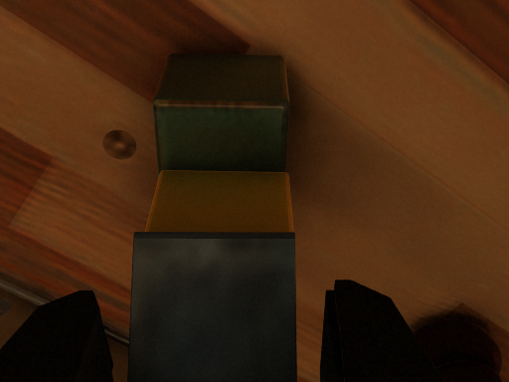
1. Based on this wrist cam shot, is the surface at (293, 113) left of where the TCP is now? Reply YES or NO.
NO.
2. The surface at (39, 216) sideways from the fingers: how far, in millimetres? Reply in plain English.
The arm's lateral step to align the jaws with the surface at (39, 216) is 57mm to the left.
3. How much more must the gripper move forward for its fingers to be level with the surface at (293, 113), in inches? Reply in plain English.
The remaining forward travel before the fingers are even with the surface at (293, 113) is 2.5in.
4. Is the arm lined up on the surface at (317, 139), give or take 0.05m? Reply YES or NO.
YES.
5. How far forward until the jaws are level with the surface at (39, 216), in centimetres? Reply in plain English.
Looking down the gripper's axis, the fingertips are behind the surface at (39, 216) by 6.3cm.
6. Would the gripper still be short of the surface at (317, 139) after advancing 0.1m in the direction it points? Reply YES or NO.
NO.
